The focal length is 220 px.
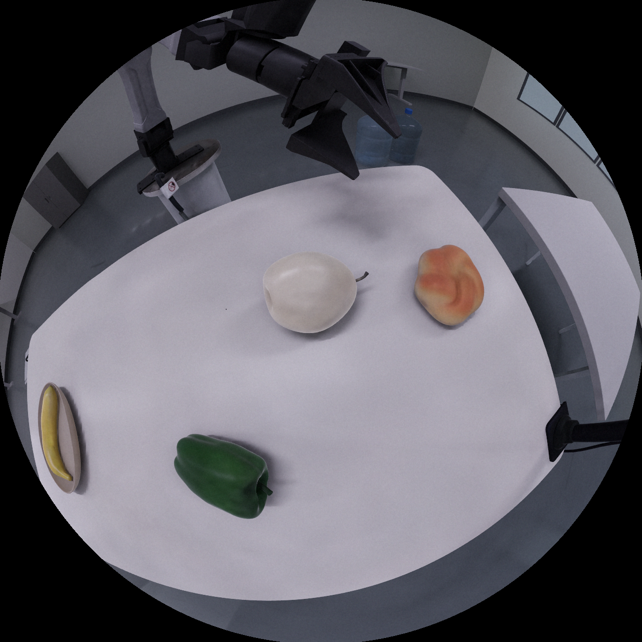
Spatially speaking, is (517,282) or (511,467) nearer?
(511,467)

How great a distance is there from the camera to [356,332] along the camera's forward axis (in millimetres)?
236

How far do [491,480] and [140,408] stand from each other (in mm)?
457

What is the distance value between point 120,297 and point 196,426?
0.852 ft

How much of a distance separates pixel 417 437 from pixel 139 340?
0.370 meters

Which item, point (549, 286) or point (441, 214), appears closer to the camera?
point (441, 214)

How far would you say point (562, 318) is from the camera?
3.225 ft

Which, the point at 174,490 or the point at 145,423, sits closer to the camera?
the point at 174,490

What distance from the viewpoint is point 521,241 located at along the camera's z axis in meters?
1.204

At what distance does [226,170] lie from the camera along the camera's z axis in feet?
4.963

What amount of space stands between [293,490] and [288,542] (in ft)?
0.246

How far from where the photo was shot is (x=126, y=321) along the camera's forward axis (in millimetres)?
251

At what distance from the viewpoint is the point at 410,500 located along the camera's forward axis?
0.563 ft

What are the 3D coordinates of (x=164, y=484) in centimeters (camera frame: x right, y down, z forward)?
(-19.6, 20.6, 17.7)

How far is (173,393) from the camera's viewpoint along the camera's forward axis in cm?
21.7

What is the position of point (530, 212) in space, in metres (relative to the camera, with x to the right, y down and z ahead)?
(0.492, -0.255, 0.313)

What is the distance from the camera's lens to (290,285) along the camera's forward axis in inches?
6.88
